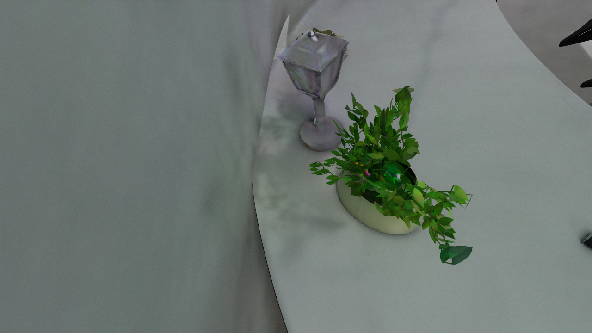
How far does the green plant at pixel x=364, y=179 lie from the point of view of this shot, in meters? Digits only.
0.379
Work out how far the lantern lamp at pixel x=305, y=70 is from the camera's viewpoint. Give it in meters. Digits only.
0.403
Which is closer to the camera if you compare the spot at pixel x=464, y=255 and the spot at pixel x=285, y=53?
spot at pixel x=464, y=255
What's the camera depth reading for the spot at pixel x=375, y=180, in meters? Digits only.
0.375
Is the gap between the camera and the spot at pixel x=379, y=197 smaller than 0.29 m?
No
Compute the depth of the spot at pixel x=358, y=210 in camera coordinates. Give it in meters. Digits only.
0.415
